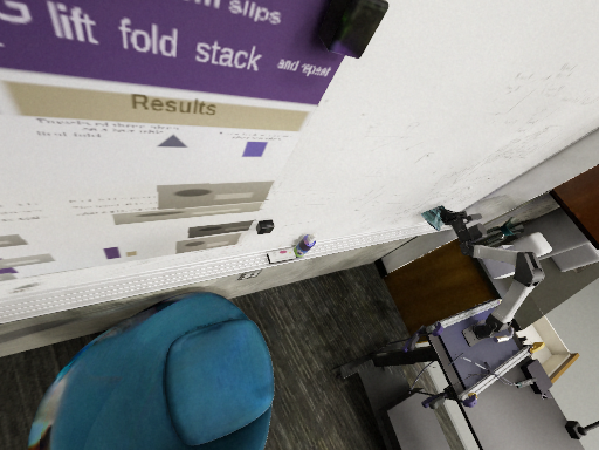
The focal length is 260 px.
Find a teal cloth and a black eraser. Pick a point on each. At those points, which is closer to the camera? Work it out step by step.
Teal cloth: pixel (432, 217), depth ~ 140.9 cm
Black eraser: pixel (346, 28), depth ~ 34.5 cm
Depths: 34.5 < 140.9
Closer: black eraser
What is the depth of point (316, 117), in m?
0.535
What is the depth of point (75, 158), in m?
0.430
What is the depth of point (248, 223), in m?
0.844
